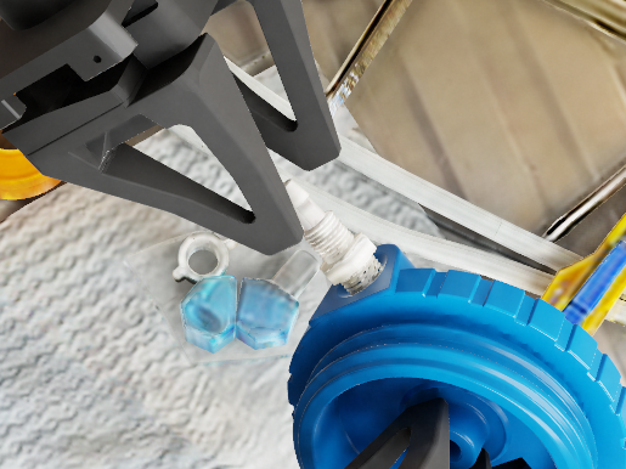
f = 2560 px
The camera is separated from the brass angle bracket at 597,7 by 989 millimetres.
The distance from the camera to pixel 83,112 comes out to 713 millimetres.
Pixel 26,467 appears at a camera distance of 926 millimetres.
